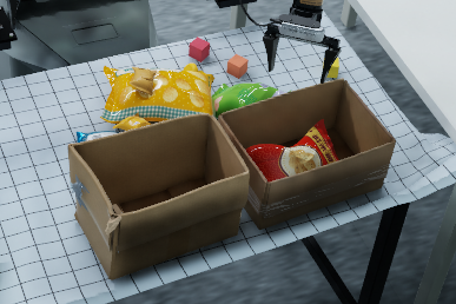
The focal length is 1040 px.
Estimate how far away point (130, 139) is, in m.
1.984
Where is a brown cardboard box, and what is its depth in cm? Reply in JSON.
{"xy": [198, 193], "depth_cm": 191.0}
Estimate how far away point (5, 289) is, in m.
1.910
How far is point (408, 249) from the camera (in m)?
3.136
